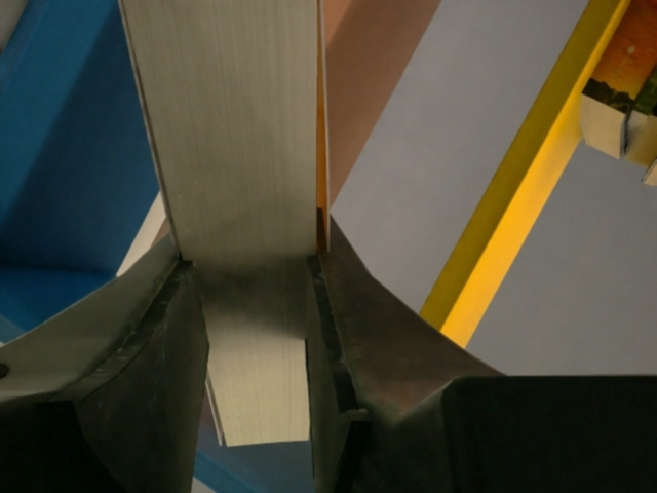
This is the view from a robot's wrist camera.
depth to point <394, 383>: 71 millimeters
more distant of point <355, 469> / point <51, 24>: Point <51, 24>
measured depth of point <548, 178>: 449 millimeters
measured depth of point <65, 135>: 474 millimeters
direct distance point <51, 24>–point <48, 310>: 161 millimeters
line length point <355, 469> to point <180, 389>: 45 millimeters
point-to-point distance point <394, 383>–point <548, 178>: 401 millimeters
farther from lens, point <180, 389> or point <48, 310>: Point <48, 310>
